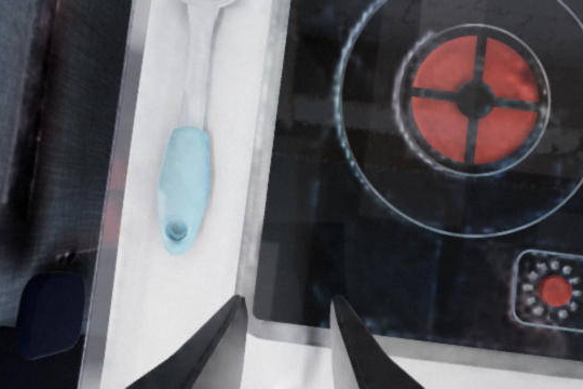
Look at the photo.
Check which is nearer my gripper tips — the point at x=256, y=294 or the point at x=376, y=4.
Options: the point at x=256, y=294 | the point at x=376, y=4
the point at x=256, y=294
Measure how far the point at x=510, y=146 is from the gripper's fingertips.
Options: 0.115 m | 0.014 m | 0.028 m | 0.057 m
0.115 m
